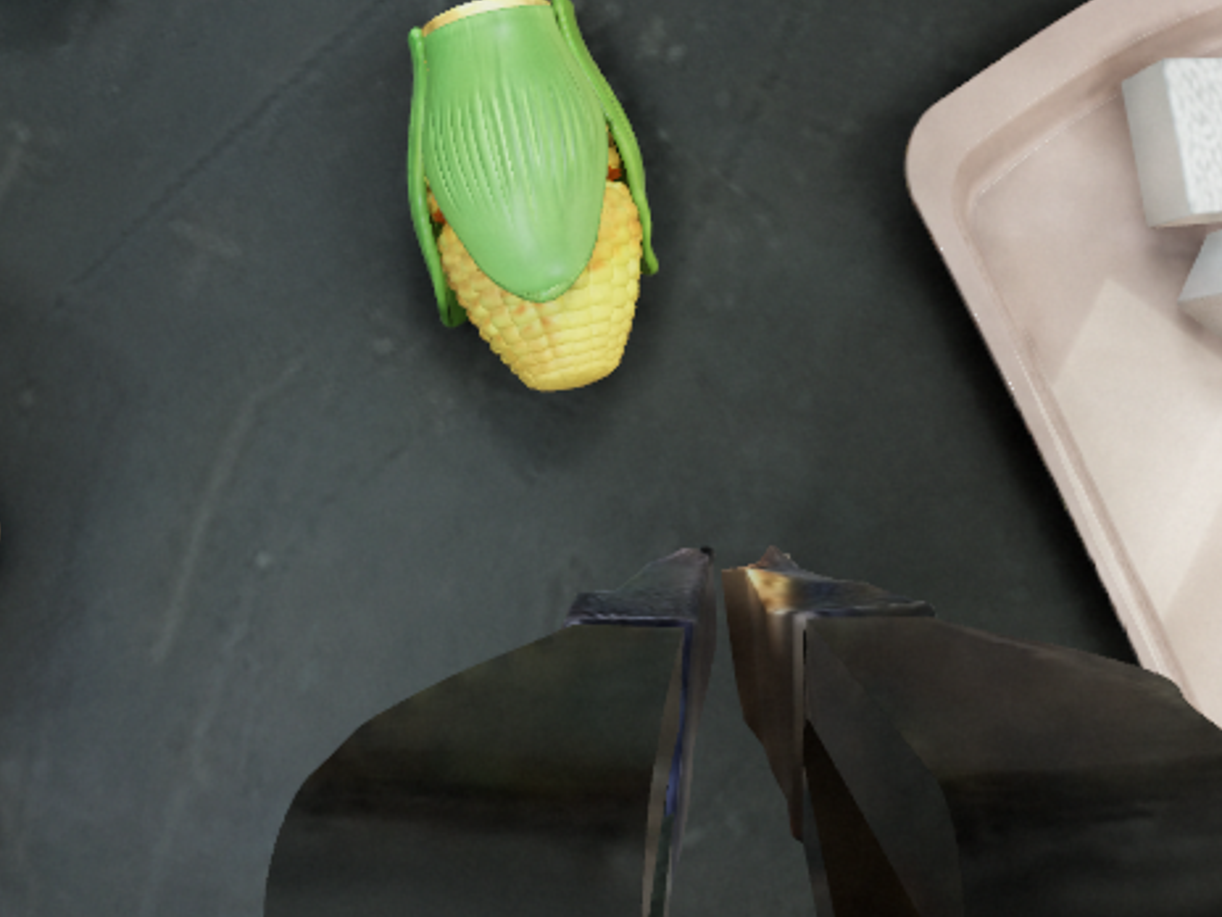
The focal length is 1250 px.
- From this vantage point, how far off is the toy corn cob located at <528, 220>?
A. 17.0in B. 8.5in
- B.
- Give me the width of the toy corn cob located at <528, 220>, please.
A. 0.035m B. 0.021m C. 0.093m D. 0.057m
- A.
